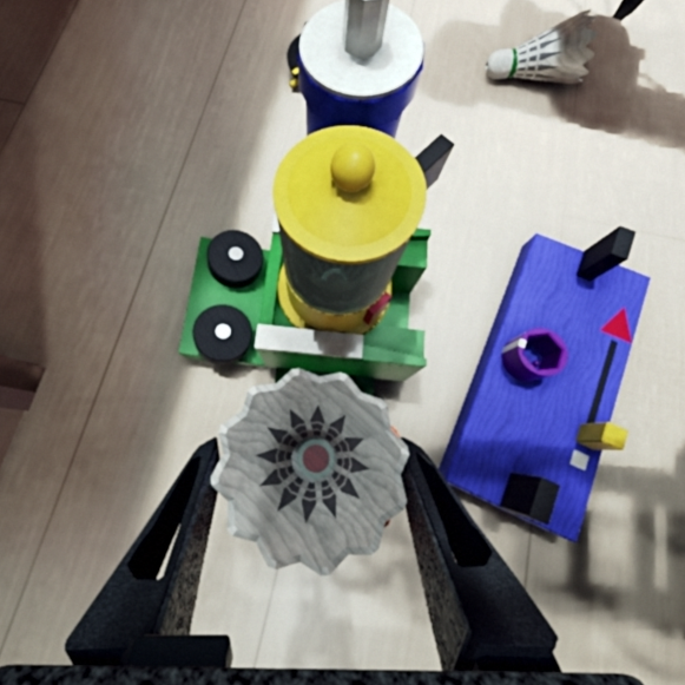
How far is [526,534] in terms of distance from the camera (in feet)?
1.129

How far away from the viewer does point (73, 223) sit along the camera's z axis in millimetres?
379

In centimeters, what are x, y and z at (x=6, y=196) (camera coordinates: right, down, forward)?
(-35.0, -15.2, 38.1)

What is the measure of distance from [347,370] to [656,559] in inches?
11.55

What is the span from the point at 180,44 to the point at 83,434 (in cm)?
44.4

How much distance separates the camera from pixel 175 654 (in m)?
0.069

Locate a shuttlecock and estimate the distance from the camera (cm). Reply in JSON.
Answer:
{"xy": [330, 440], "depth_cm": 18.9}

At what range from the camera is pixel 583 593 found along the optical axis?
0.337 m

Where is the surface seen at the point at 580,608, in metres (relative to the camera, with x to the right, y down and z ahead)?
(0.186, 0.212, 0.334)

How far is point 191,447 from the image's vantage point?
33.7 centimetres

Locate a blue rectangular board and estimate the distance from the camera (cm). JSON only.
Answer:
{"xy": [542, 336], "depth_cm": 33.5}

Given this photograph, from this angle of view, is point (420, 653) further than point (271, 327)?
Yes

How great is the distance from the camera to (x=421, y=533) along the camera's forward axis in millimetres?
118

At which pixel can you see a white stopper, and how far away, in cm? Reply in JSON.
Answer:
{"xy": [374, 34], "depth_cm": 23.7}

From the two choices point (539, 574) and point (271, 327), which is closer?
point (271, 327)

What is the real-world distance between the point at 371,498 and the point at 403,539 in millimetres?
224

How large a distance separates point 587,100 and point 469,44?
145mm

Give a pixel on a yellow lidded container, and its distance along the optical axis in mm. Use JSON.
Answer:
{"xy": [354, 208], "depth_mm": 182}

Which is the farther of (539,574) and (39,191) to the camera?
(39,191)

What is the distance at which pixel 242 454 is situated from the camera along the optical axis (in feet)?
0.467

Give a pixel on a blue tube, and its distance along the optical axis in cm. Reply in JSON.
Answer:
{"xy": [380, 117], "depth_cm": 26.3}

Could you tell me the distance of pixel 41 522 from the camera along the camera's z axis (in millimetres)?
311
